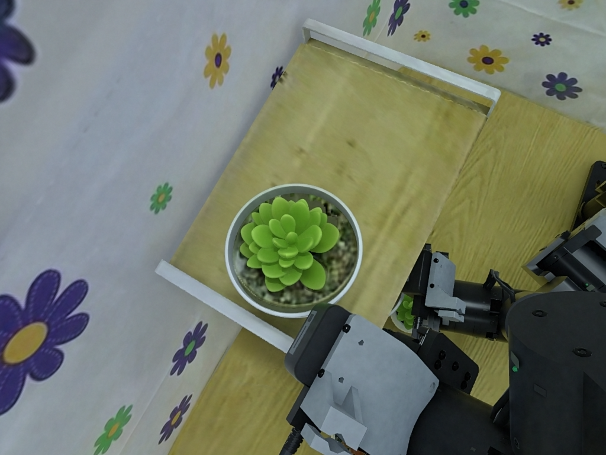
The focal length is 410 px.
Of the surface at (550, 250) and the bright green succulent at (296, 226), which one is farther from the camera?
surface at (550, 250)

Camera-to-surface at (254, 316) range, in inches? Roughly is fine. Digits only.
13

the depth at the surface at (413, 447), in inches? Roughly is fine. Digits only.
8

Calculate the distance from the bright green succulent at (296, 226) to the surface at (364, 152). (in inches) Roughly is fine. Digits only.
6

